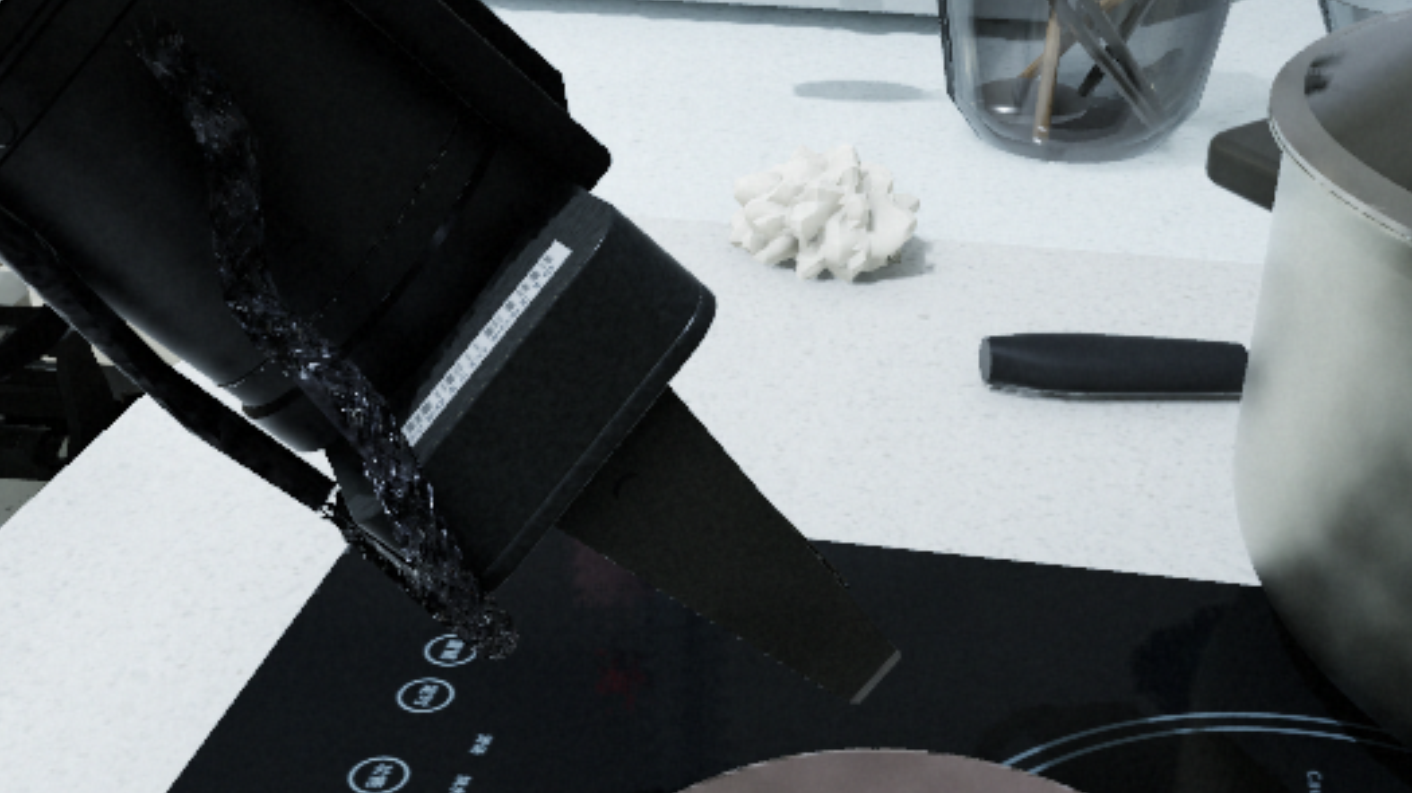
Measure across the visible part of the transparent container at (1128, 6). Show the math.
Physical size ≈ 12.1 cm
Edge pixels: (938, 6), (1231, 6)
Size in the image = 1231 - 938 = 293 px
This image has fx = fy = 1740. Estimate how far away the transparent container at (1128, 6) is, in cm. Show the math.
Depth = focal length · physical size / size in the image = 1740 · 12.1 / 293 = 71.9 cm
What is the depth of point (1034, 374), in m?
0.552
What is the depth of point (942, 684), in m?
0.418
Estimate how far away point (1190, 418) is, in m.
0.548
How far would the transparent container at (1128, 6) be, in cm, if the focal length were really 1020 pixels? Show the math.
Depth = focal length · physical size / size in the image = 1020 · 12.1 / 293 = 42.1 cm
